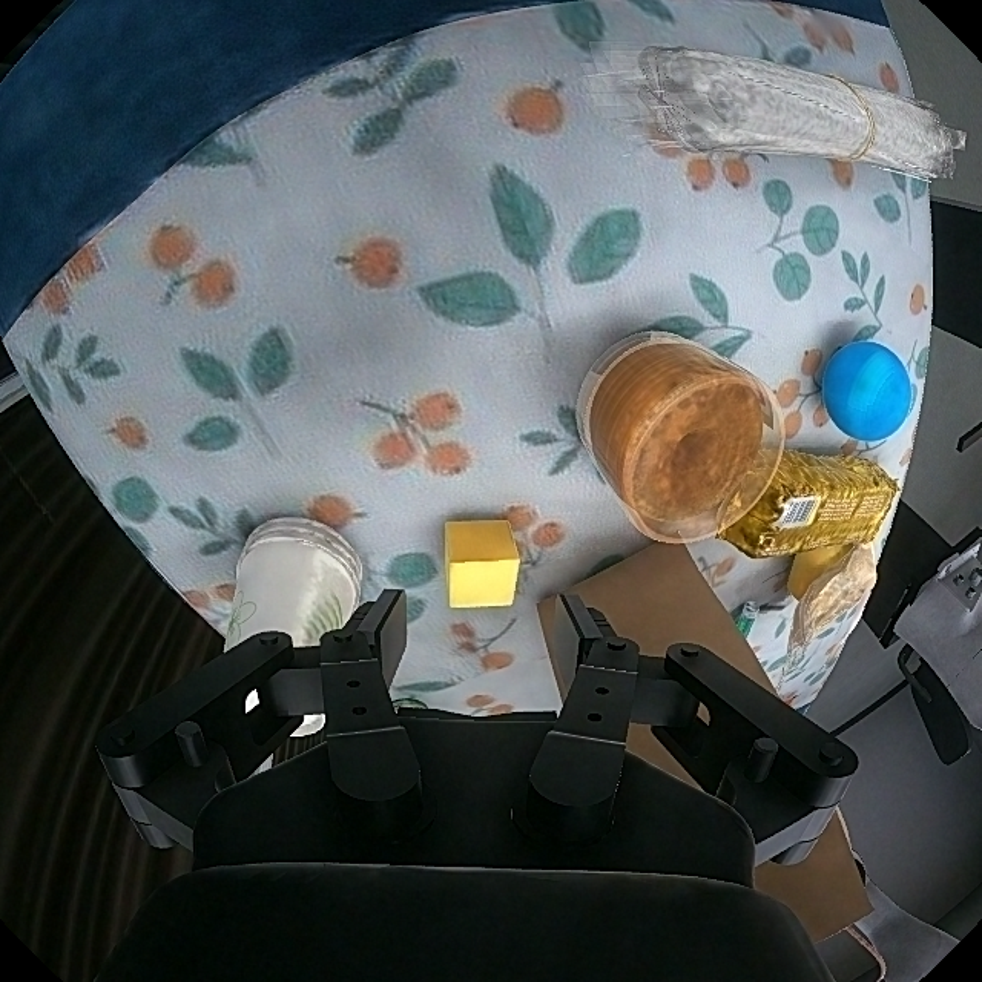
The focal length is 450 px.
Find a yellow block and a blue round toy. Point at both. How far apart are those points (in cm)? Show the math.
Yellow block: at (474, 573), depth: about 22.5 cm
Blue round toy: at (867, 401), depth: about 18.6 cm
Difference in the image plane: about 23.8 cm
Depth difference = 22.5 - 18.6 = 3.9 cm
Straight-line distance = sqrt(difference in the image plane^2 + depth difference^2) = sqrt(23.8^2 + 3.9^2) = 24.1 cm
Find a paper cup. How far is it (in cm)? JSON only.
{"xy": [295, 531], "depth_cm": 22.5}
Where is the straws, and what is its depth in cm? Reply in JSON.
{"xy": [655, 92], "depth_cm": 10.3}
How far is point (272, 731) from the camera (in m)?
0.089
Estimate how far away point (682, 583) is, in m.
0.251
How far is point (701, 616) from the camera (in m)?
0.231
